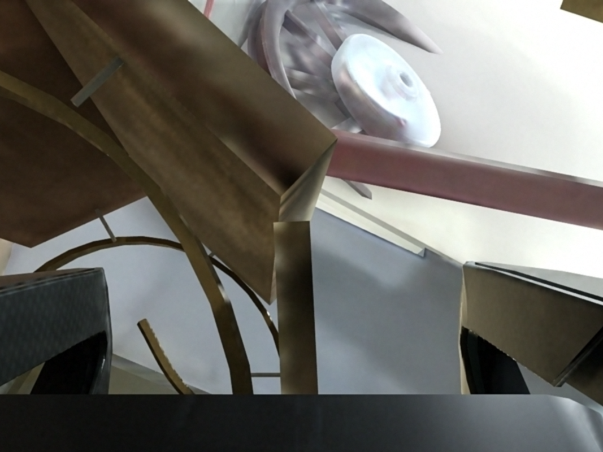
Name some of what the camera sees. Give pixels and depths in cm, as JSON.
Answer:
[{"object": "white disc", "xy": [387, 113], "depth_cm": 94.8}, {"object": "slatted wooden container", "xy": [231, 156], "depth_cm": 11.1}, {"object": "red chair", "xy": [539, 202], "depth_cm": 63.4}]

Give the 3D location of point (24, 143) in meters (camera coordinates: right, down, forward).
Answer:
(-0.072, -0.021, 0.214)

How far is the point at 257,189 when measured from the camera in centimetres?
11.6

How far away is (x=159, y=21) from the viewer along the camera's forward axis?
0.364ft

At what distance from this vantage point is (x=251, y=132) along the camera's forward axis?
10.8 centimetres

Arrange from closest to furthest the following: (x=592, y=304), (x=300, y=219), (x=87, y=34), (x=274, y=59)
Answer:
1. (x=592, y=304)
2. (x=87, y=34)
3. (x=300, y=219)
4. (x=274, y=59)

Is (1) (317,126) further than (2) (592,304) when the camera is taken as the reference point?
Yes

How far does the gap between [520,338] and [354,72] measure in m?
0.883

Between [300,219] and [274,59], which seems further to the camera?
[274,59]

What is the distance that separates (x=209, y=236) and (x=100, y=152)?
0.042 meters

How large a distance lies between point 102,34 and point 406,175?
539mm

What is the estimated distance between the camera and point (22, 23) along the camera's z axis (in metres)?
0.157

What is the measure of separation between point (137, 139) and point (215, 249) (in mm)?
102

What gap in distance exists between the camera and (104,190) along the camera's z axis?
283 millimetres

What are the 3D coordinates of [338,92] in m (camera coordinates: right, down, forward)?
(0.044, -0.157, 0.963)

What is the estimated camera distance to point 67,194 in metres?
0.270

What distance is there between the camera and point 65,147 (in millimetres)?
229

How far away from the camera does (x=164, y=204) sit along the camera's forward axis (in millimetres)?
114
